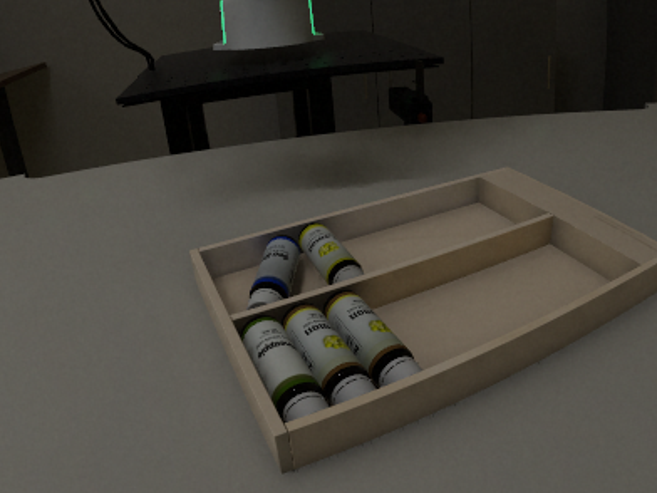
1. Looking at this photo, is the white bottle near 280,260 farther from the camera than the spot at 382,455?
yes
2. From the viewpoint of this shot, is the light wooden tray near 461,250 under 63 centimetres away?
yes
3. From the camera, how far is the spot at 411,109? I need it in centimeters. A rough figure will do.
71
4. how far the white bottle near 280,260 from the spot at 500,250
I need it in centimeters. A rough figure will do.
15
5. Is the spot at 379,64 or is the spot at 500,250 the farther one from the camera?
spot at 379,64
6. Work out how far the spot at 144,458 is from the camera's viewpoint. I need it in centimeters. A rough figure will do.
22
